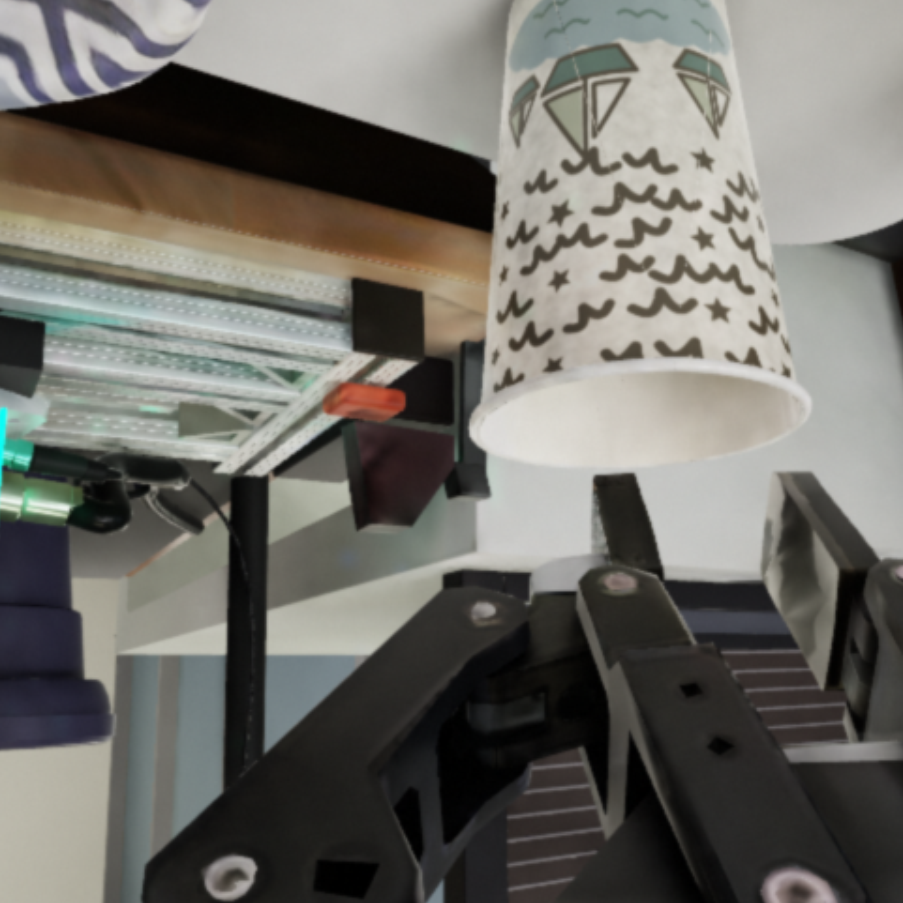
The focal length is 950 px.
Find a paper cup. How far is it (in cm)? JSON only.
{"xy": [695, 331], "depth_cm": 20.1}
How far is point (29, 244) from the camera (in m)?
0.392
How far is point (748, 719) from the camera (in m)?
0.093
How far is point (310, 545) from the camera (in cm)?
98.7
